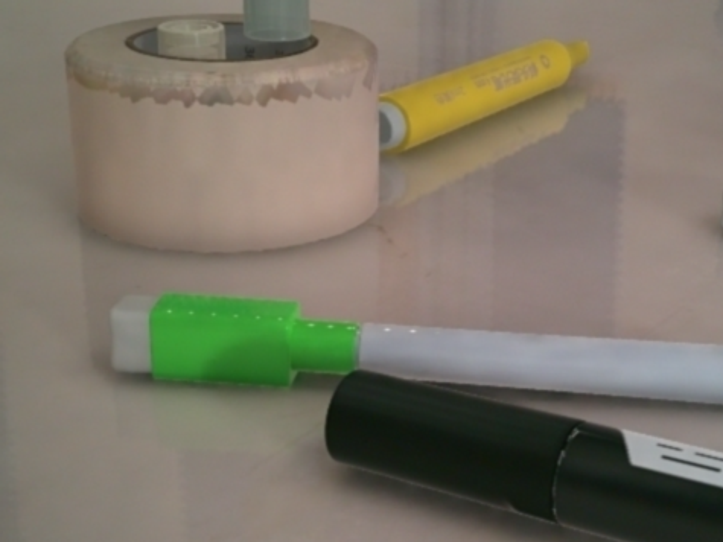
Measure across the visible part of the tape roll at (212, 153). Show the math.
Physical size ≈ 6.7 cm
Opposite edges: (70, 133), (379, 133)
Apparent size = 379 − 70 = 309 px
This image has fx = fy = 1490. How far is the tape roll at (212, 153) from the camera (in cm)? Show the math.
Depth = focal length × physical size / apparent size = 1490 × 6.7 / 309 = 32.3 cm
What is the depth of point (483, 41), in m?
0.53
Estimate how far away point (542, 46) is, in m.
0.45
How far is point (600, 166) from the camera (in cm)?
38.8
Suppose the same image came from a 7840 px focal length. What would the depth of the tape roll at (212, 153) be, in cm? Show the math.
Depth = focal length × physical size / apparent size = 7840 × 6.7 / 309 = 170.0 cm
